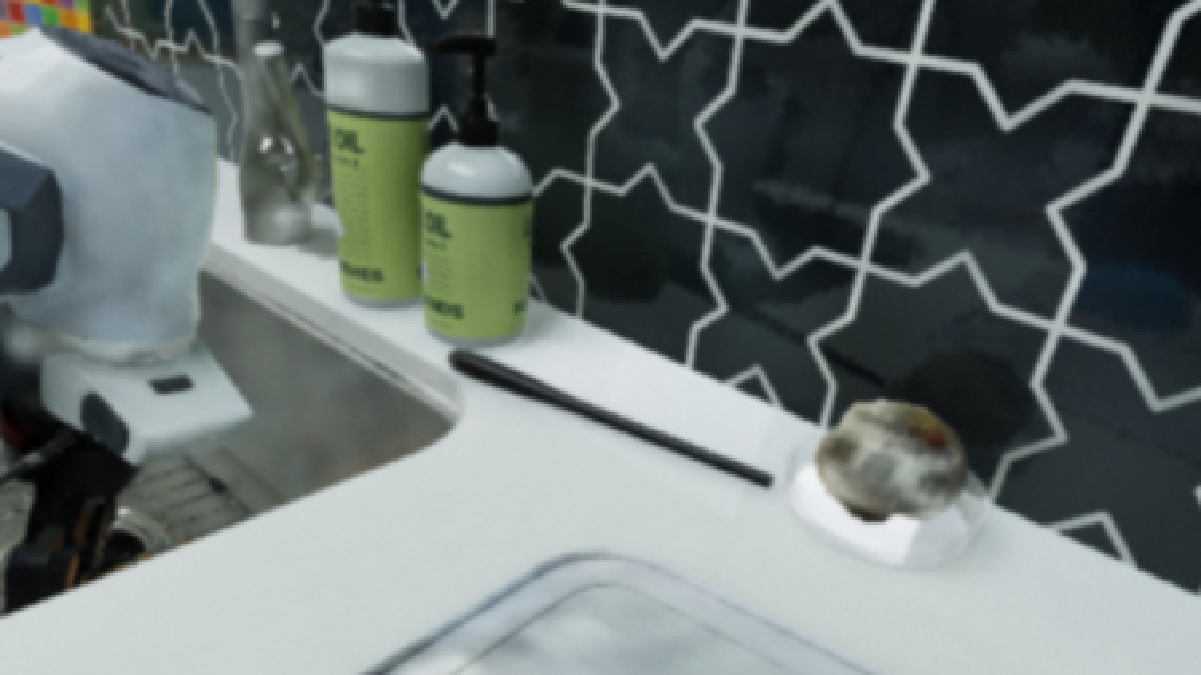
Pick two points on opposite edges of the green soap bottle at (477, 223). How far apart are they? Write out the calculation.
Actual size ≈ 19.1 cm
Edges: (477, 32), (477, 347)
Apparent size = 347 − 32 = 315 px
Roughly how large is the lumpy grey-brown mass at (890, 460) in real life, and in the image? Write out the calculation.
Actual size ≈ 7.3 cm
Edges: (814, 460), (967, 460)
Apparent size = 967 − 814 = 153 px
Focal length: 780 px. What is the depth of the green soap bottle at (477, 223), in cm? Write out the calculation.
Distance = focal length × actual size / apparent size = 780 × 19.1 / 315 = 47.3 cm
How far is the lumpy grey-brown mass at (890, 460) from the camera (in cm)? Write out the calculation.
Distance = focal length × actual size / apparent size = 780 × 7.3 / 153 = 37.2 cm
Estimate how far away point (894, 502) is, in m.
0.38
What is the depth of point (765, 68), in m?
0.44
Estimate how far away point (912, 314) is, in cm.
43.5
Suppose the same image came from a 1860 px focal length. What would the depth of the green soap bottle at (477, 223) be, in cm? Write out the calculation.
Distance = focal length × actual size / apparent size = 1860 × 19.1 / 315 = 112.8 cm
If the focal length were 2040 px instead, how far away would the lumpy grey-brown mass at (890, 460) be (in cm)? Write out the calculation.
Distance = focal length × actual size / apparent size = 2040 × 7.3 / 153 = 97.3 cm
